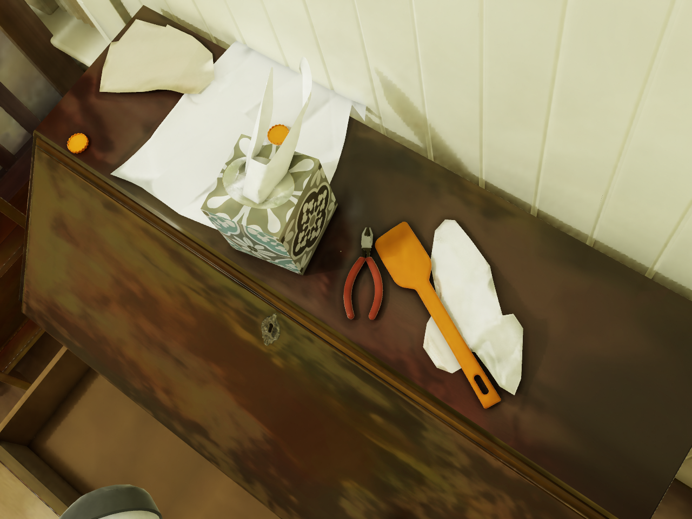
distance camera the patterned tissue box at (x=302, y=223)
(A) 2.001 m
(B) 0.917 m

B

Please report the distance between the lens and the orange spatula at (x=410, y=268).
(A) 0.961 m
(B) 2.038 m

A

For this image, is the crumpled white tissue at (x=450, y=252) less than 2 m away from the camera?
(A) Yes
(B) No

A

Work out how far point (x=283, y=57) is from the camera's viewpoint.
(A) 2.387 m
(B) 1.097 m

B

